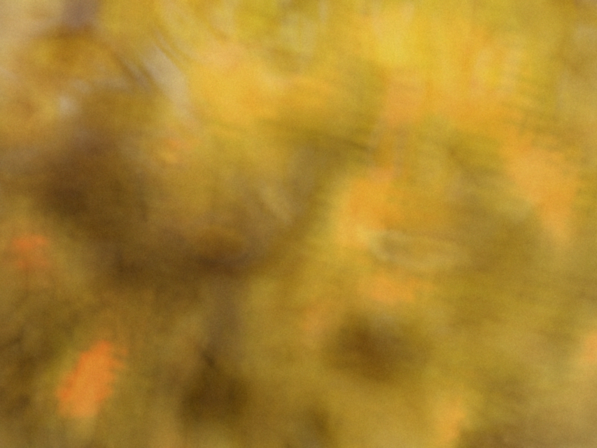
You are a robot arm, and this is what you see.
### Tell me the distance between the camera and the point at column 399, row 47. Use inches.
Depth: 2.8 in.

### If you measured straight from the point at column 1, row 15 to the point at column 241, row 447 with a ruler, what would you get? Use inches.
Somewhere around 2.5 in.

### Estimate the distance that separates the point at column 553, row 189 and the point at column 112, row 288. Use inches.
It's about 2.3 in.

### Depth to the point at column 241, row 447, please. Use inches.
I'd say 2.9 in.

